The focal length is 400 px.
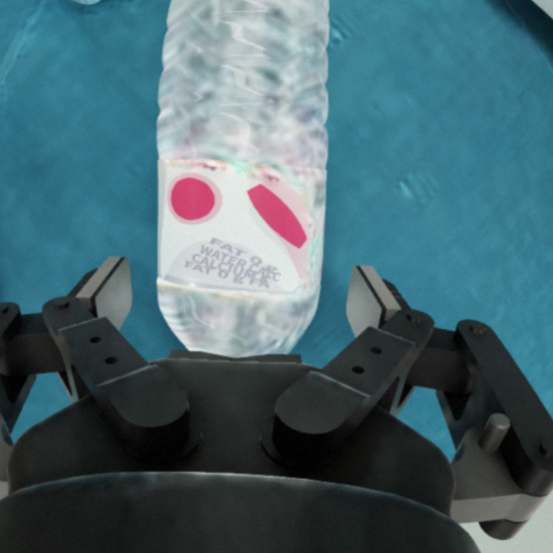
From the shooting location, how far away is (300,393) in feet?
0.22

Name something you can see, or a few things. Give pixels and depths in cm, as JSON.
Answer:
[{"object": "large clear bottle", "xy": [248, 292], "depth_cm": 13.9}]

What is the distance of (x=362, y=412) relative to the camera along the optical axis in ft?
0.23

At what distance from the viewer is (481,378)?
0.287ft

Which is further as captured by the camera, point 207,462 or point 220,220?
point 220,220

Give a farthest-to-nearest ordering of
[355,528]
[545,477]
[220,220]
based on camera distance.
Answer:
1. [220,220]
2. [545,477]
3. [355,528]

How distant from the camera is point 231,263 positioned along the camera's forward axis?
136mm

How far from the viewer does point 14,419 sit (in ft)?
0.28

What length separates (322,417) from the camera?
0.06 m

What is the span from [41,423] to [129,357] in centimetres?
2.3

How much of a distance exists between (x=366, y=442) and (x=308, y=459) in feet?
0.04

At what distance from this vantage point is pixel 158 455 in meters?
0.06

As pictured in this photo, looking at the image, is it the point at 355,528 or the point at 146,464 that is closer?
the point at 355,528

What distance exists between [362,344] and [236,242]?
0.06 m

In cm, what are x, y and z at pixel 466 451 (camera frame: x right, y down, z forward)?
(4.1, 3.7, 7.3)

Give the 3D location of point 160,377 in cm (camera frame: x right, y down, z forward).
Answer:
(-2.1, 1.8, 6.8)

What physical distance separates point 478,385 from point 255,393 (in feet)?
0.18

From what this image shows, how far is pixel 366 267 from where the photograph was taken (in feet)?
0.48
